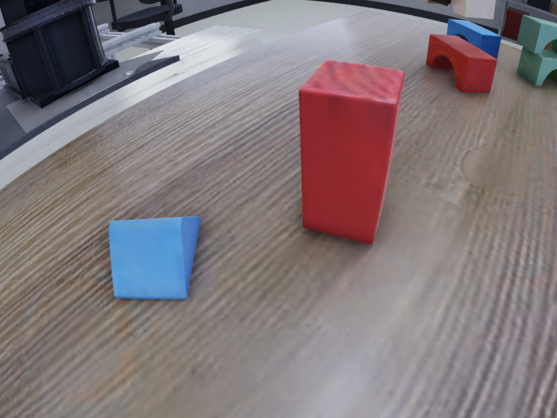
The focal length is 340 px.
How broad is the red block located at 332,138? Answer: 2.9 cm.
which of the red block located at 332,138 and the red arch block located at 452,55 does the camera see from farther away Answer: The red arch block.
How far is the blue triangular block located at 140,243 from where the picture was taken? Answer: 11.2 cm.
